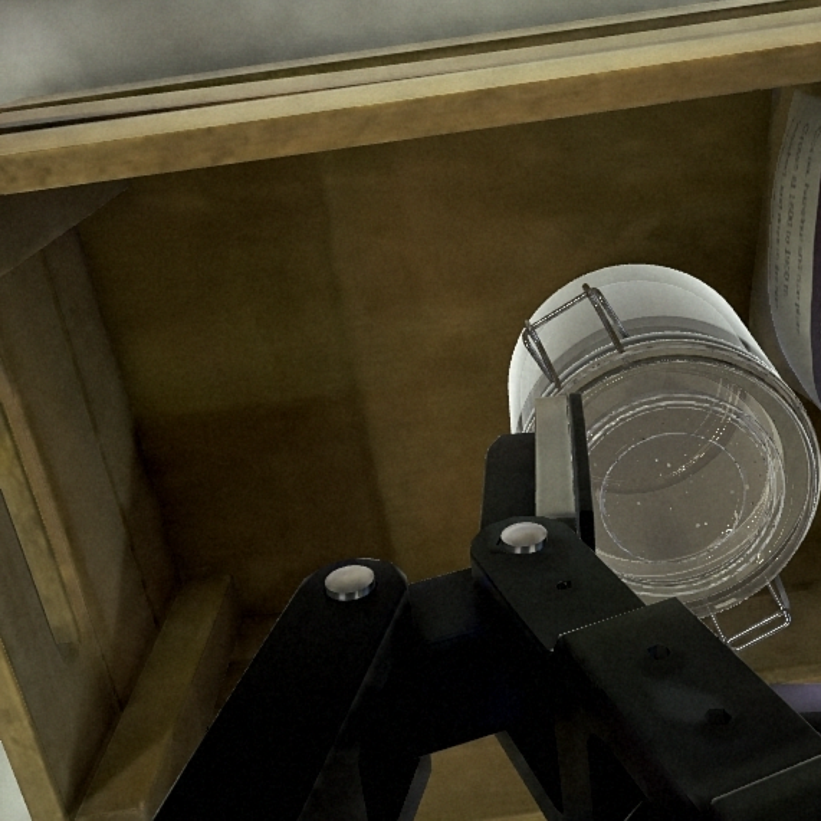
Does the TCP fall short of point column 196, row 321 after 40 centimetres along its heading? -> No.
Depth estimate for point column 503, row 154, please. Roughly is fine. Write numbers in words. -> Thirty-eight centimetres.
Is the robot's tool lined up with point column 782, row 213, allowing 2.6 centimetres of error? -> No.
